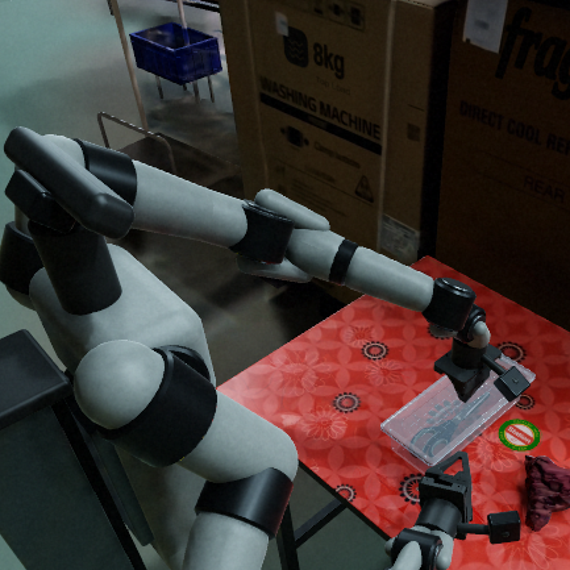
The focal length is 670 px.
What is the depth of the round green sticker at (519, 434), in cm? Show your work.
True size ≈ 7.5 cm
Edges: (500, 425), (538, 444)
Size in pixels = sqrt((538 - 500)^2 + (444 - 425)^2) = 42 px
Distance from the camera = focal length * true size / size in pixels = 670 * 7.5 / 42 = 119.6 cm
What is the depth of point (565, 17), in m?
1.32
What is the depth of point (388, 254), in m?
2.11
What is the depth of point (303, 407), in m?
1.24
